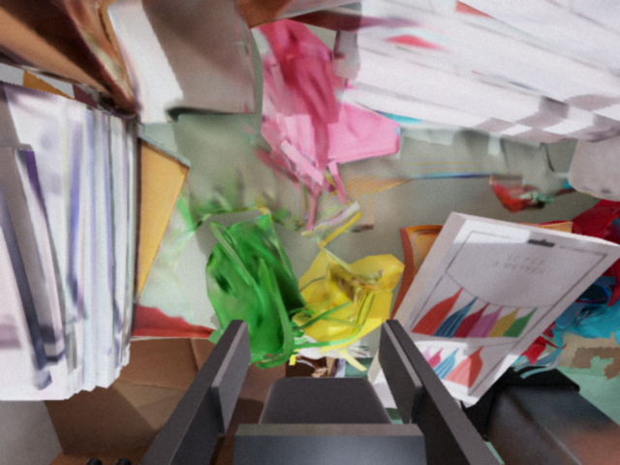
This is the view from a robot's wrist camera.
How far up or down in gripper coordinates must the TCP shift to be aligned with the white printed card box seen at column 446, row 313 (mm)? 50 millimeters down
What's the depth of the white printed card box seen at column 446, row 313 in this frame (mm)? 214 millimeters
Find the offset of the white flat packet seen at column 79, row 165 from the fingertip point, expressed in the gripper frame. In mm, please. 221 millimeters left, 109 millimeters up, 95 millimeters forward
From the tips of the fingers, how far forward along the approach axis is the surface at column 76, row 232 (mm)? 93 millimeters
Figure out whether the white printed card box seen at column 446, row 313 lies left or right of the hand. right
